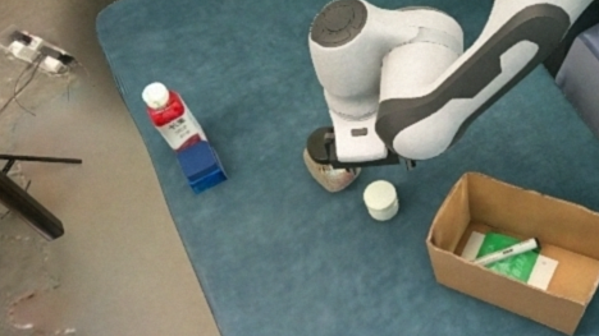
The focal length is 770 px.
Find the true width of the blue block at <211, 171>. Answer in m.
0.07 m

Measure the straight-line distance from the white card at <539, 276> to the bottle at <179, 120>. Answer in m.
0.66 m

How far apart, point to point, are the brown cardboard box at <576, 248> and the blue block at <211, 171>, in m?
0.63 m

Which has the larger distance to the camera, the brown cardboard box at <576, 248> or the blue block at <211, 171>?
the blue block

